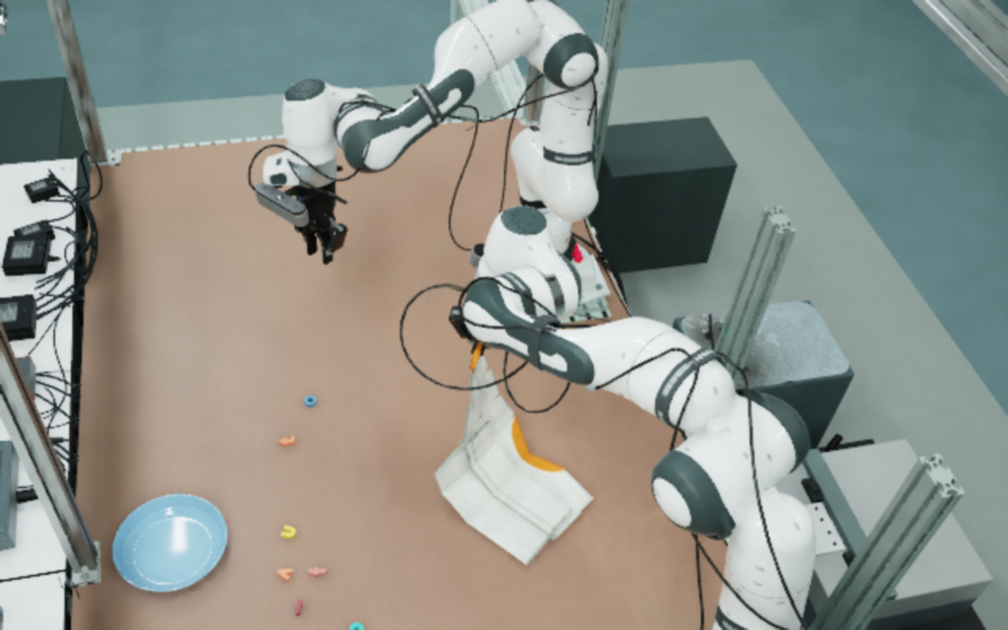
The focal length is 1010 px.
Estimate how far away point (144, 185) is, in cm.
252.3
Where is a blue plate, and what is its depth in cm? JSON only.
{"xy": [170, 556], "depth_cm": 182.7}
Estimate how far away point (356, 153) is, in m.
1.70
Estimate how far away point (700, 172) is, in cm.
324.7
